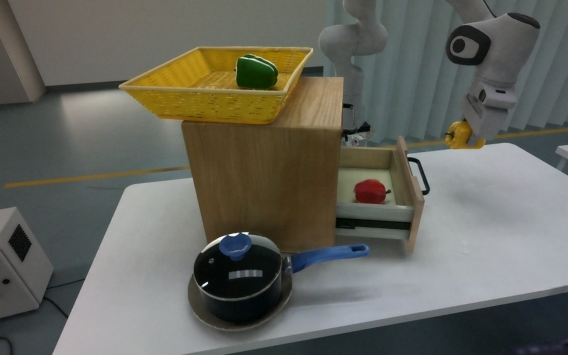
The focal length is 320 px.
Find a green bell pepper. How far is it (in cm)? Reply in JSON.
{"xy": [246, 66], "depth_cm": 70.8}
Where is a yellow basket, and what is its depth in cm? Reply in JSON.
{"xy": [282, 57], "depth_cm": 85.7}
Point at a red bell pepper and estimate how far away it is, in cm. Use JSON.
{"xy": [366, 193], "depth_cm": 78.2}
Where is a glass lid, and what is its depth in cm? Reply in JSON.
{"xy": [248, 262], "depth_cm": 60.7}
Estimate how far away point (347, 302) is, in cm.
65.3
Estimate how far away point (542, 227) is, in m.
0.823
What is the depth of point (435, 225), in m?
0.841
